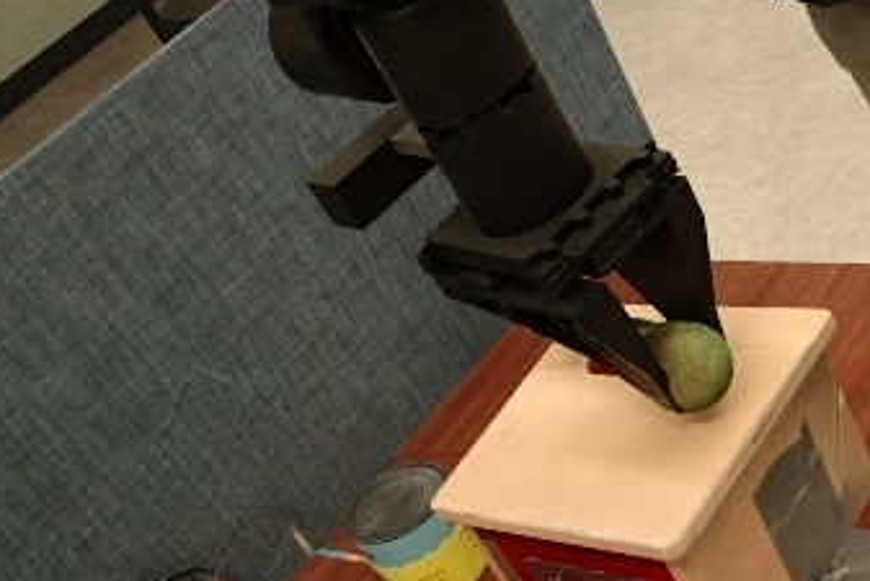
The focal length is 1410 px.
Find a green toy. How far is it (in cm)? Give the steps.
Location: (700, 349)
Edge pixels: (674, 320), (717, 402)
Apparent size = √((717 − 674)² + (402 − 320)²) = 93 px
Actual size ≈ 4.0 cm
Depth = focal length × actual size / apparent size = 1410 × 4.0 / 93 = 60.6 cm
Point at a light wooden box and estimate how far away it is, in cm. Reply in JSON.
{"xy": [791, 522], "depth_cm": 64.9}
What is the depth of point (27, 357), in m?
0.74
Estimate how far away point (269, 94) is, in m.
0.83
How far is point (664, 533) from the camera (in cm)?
58.0
